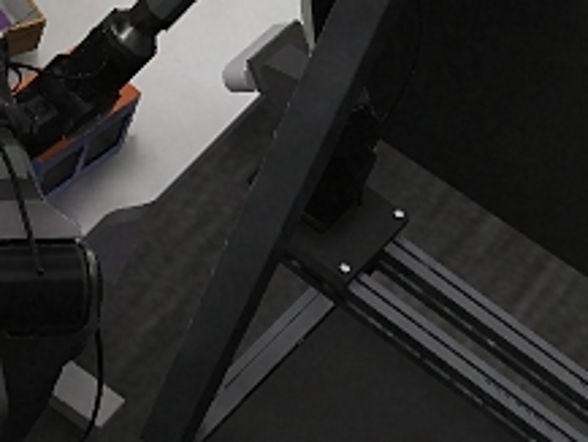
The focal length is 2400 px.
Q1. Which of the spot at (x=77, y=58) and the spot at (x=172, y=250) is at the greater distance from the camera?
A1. the spot at (x=172, y=250)

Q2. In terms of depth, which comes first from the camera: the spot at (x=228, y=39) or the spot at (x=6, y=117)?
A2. the spot at (x=6, y=117)

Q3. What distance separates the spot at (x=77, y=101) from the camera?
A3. about 2.19 meters

